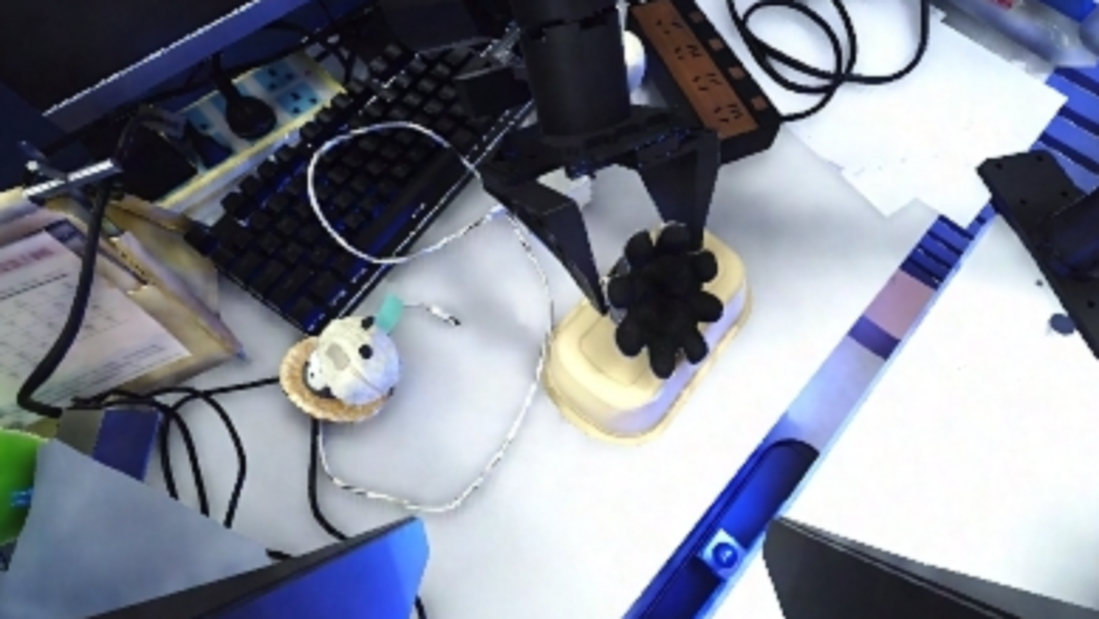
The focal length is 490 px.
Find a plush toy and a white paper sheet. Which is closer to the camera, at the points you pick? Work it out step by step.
Plush toy: at (360, 357), depth ≈ 32.7 cm
White paper sheet: at (871, 139), depth ≈ 46.8 cm
Compare the depths: 32.7 < 46.8
Answer: plush toy
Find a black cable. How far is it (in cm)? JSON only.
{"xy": [72, 326], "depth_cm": 28.1}
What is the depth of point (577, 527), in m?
0.341
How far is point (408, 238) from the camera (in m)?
0.408
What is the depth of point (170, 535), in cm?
28.8
